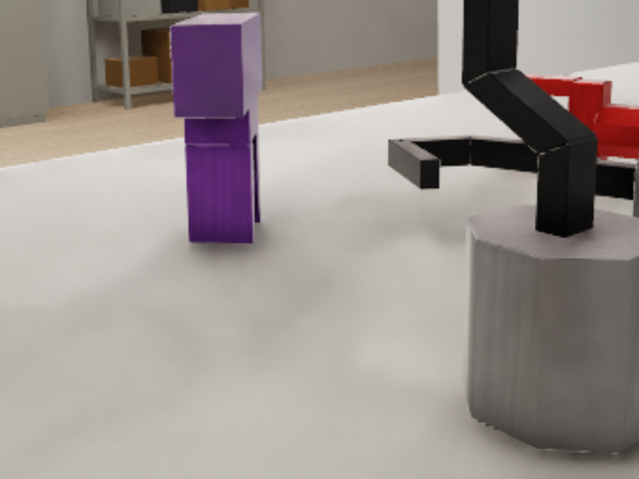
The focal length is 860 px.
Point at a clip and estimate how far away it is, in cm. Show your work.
Location: (221, 180)
Edge pixels: (215, 13), (215, 243)
Apparent size = 243 − 13 = 230 px
Actual size ≈ 4.5 cm
Distance = focal length × actual size ÷ apparent size = 860 × 4.5 ÷ 230 = 16.8 cm
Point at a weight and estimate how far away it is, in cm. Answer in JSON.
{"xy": [545, 317], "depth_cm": 9.2}
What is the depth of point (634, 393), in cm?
9.4
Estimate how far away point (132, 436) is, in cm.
10.2
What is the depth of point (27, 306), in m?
0.144
